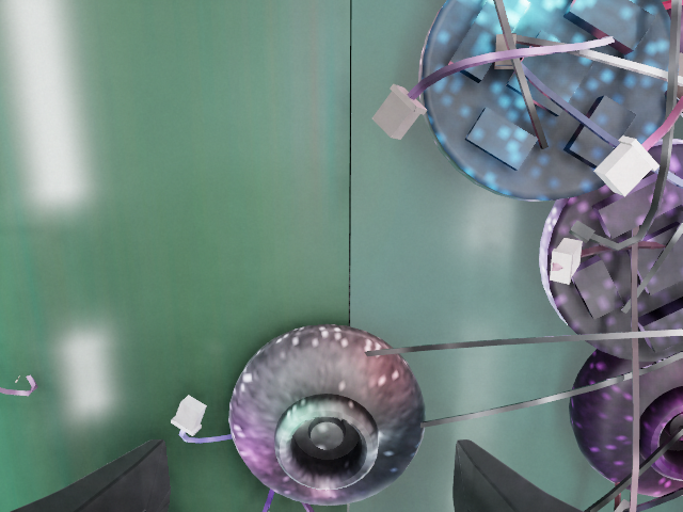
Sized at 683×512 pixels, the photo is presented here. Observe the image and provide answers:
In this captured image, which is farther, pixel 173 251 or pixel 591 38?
pixel 173 251

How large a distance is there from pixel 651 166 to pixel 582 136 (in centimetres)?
1.8

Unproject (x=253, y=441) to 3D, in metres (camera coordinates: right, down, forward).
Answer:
(-0.018, 0.039, 0.138)

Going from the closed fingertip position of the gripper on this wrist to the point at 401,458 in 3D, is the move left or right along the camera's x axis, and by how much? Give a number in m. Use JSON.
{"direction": "right", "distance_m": 0.019}

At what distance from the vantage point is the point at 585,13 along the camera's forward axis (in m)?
0.105

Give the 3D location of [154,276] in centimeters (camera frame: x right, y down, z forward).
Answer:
(-4.0, 0.4, 14.1)

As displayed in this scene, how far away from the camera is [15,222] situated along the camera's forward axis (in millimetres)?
137

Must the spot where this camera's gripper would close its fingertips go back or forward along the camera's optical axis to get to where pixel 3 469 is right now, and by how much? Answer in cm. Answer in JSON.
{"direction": "forward", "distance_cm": 2.3}

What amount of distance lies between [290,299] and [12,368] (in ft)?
0.213

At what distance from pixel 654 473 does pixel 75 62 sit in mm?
144

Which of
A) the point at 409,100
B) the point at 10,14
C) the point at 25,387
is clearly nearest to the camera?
the point at 409,100

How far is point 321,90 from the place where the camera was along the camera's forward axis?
128 millimetres

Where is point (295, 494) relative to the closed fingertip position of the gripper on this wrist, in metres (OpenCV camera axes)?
(-0.004, 0.009, 0.008)

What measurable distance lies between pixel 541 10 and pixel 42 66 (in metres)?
0.092

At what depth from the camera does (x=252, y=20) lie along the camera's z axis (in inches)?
4.86

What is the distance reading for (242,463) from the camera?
157 mm

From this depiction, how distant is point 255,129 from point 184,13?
2.5cm

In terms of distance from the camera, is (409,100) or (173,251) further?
(173,251)

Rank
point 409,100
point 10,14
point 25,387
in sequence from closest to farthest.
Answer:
point 409,100 < point 10,14 < point 25,387

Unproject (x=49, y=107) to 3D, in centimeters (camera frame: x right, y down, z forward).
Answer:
(-5.7, -2.9, 12.9)

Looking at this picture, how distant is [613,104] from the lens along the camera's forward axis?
4.18 inches

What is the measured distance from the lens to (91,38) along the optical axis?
12.4cm

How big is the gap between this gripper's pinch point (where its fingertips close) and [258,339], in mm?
29

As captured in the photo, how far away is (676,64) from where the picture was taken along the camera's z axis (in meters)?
0.096

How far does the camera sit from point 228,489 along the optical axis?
0.160m

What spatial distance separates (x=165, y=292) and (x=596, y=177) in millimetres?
89

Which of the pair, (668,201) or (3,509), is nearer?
(668,201)
